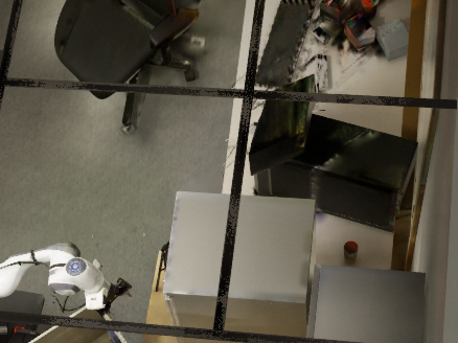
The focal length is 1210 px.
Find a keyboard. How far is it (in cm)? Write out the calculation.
Location: (291, 26)
Edge pixels: (269, 36), (302, 46)
Apparent size = √((302 − 269)² + (46 − 36)²) = 34 px
Physical size ≈ 15.0 cm
Distance = focal length × physical size ÷ apparent size = 1210 × 15.0 ÷ 34 = 533.8 cm
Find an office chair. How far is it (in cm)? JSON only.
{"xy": [106, 32], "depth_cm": 574.9}
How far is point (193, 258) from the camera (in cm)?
404.7
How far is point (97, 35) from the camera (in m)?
5.752
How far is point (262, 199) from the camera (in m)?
4.090
